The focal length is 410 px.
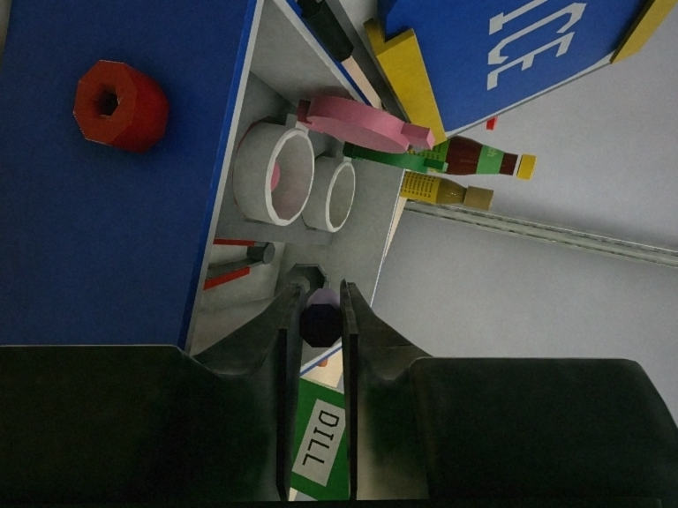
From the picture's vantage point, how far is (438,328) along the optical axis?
0.74 meters

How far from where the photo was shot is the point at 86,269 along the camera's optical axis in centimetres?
11.9

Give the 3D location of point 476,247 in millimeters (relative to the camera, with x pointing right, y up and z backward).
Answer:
(270, 13, -803)

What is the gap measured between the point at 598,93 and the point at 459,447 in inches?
24.88

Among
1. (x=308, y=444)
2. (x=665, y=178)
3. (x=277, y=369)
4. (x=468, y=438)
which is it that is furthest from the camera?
(x=665, y=178)

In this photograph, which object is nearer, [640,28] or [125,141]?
[125,141]

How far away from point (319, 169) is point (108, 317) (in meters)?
0.16

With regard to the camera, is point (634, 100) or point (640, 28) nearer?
point (640, 28)

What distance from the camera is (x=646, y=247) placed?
72.0 cm

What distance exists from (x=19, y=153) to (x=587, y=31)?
23.2 cm

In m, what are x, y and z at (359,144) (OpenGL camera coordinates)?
(0.011, 0.056, -0.208)

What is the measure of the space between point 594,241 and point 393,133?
71.5cm

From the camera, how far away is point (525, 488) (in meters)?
0.03

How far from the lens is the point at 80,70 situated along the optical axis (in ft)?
0.39

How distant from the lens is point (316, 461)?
34.9 centimetres

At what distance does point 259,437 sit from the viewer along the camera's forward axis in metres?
0.08

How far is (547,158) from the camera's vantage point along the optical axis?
25.44 inches
